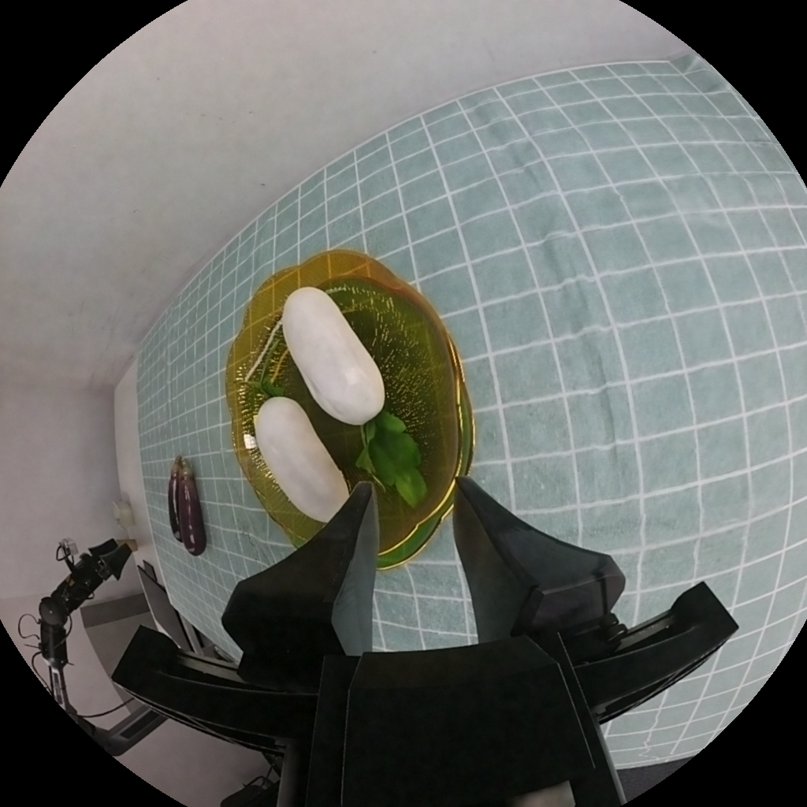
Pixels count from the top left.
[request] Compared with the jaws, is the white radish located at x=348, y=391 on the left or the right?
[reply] left
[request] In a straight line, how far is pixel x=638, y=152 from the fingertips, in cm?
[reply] roughly 32 cm
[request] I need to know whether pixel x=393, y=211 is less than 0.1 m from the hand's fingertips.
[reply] no
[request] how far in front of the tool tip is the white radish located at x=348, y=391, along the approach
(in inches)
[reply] roughly 4 in
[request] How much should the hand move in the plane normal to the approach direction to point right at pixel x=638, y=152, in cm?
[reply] right: 20 cm / up: 22 cm
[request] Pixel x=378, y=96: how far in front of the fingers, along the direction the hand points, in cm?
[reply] roughly 24 cm
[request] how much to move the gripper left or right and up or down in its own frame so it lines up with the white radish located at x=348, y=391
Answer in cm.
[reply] left: 4 cm / up: 1 cm
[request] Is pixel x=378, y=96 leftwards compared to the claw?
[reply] yes
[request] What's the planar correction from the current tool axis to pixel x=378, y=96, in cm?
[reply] left: 3 cm / up: 32 cm
